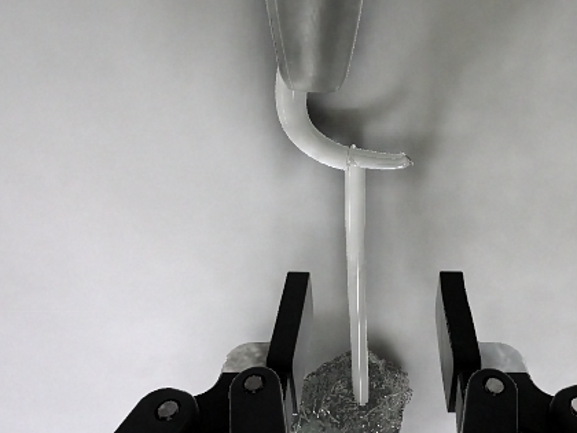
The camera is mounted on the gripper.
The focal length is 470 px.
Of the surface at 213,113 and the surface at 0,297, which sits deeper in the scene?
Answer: surface at 0,297
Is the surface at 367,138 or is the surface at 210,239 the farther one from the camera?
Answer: surface at 210,239
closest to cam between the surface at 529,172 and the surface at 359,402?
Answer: surface at 529,172
